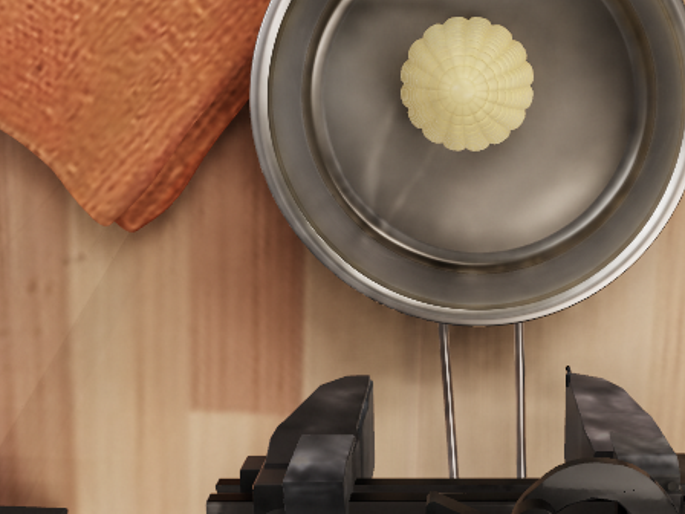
In the gripper's frame, what is the left/right and up/down move toward the spot at [23, 427]?
Left: 11.8 centimetres and down: 1.4 centimetres
wrist cam: the spot at [202, 476] above or below the jaws' center line, how far
Down: 2.7 centimetres
Please report the left/right offset of the spot at [202, 476] from the gripper.
Left: 7.1 centimetres
How deep is the spot at [23, 427] relative to the fingertips, in the gripper's pointing direction?
2.4 centimetres
